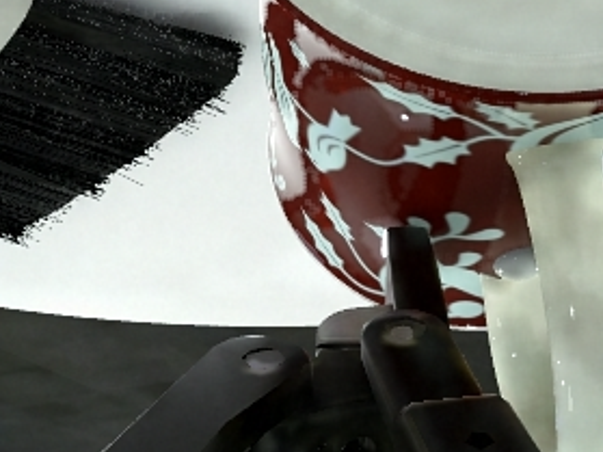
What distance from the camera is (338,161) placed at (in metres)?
0.16

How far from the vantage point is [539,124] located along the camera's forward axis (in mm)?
128

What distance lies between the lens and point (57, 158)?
0.29 metres

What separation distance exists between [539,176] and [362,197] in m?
0.04

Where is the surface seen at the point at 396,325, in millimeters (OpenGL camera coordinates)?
(13, -13, -126)

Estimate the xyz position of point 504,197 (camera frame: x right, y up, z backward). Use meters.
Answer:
(0.033, 0.005, -0.150)

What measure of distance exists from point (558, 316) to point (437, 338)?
2.5 centimetres

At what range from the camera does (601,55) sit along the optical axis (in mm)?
117

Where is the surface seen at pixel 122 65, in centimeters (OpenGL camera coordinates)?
(-4.7, 4.2, -24.2)

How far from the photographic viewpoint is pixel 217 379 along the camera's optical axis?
0.12m

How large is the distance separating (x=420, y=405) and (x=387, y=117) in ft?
0.17

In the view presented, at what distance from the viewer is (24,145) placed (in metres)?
0.28

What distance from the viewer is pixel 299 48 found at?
0.14m

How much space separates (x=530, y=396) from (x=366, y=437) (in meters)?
0.07

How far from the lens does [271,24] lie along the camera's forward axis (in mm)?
153

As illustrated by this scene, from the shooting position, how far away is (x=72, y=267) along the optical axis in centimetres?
41.9
